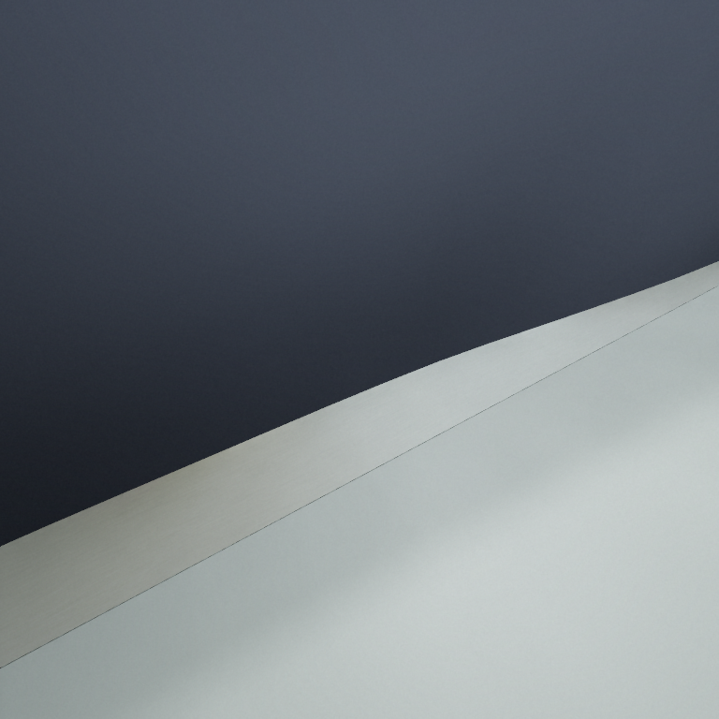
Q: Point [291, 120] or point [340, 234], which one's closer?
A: Point [291, 120]
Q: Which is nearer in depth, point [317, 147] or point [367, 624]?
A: Point [317, 147]
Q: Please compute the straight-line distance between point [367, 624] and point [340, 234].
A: 437 millimetres
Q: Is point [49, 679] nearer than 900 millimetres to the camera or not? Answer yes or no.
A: Yes
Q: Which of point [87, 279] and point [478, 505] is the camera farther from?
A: Point [478, 505]
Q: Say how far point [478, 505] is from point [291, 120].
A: 482 millimetres
